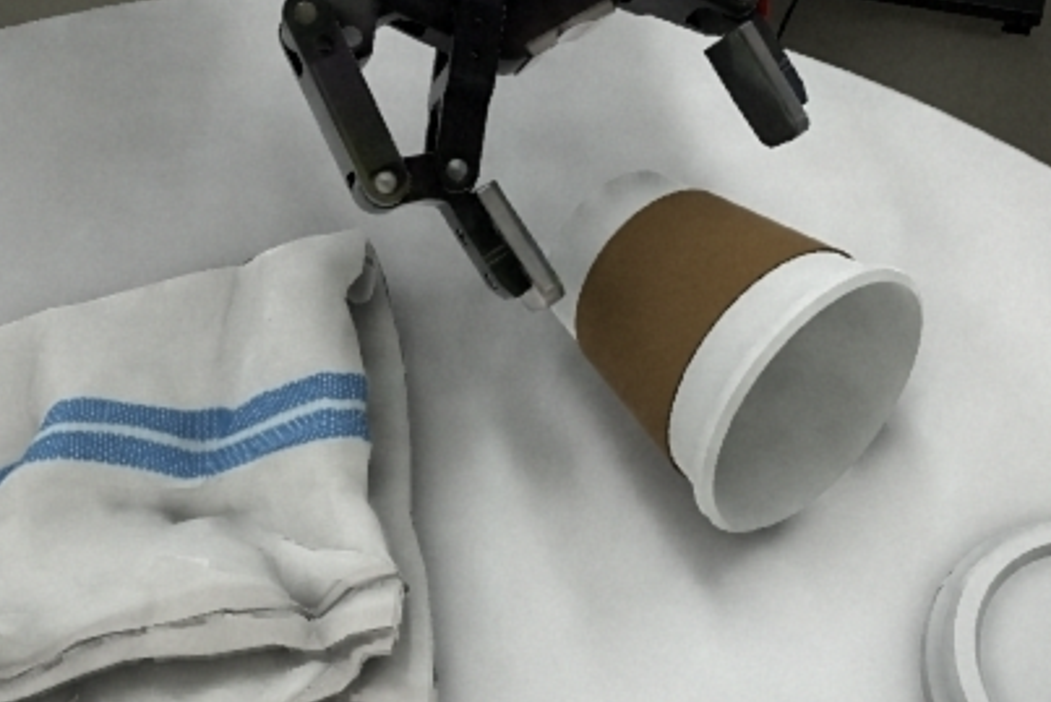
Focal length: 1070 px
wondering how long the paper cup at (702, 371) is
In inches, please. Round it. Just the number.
4
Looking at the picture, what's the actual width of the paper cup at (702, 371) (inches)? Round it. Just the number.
3
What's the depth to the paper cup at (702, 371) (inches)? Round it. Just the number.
11
